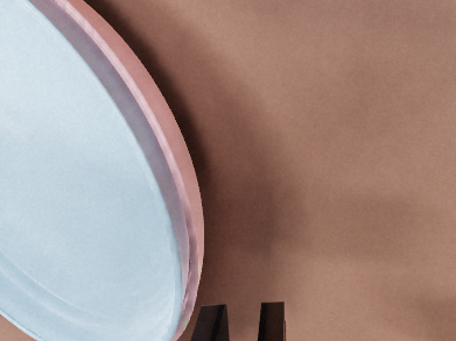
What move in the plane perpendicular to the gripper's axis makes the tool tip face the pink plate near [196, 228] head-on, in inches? left: 0.8 inches; up: 0.8 inches
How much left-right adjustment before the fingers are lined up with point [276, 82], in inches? right: 0.4 inches
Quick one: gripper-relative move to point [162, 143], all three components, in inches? left: 1.1 inches; up: 2.0 inches; forward: 1.3 inches
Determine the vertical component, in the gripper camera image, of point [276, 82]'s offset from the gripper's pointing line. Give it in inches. up: 2.8 inches
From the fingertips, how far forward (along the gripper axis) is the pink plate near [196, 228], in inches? 1.6 inches
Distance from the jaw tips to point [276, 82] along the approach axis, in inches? 1.4 inches
